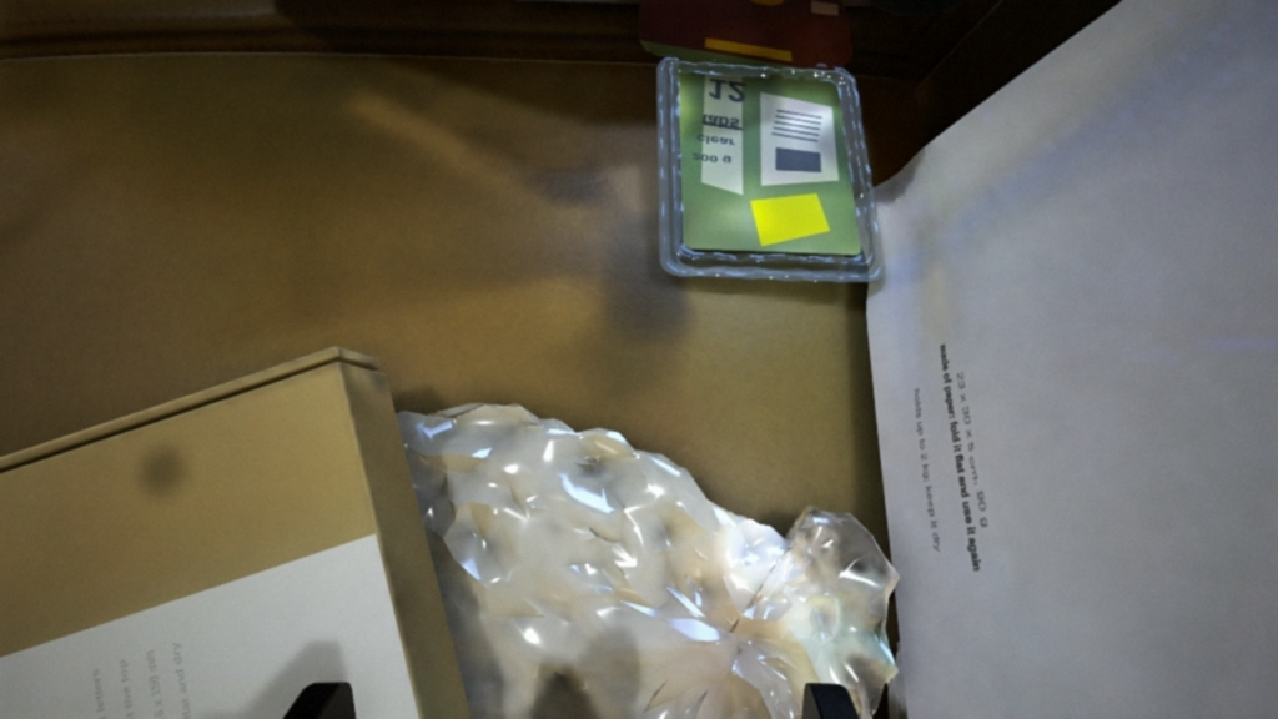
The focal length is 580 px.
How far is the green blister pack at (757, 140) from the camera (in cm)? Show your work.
Real size: about 8.6 cm
Opposite edges: (657, 150), (863, 131)
Apparent size = sqrt((863 - 657)^2 + (150 - 131)^2) = 207 px
Distance from the camera = focal length * real size / apparent size = 580 * 8.6 / 207 = 24.1 cm
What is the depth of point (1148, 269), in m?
0.143
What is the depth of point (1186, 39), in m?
0.150
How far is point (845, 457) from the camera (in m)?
0.218
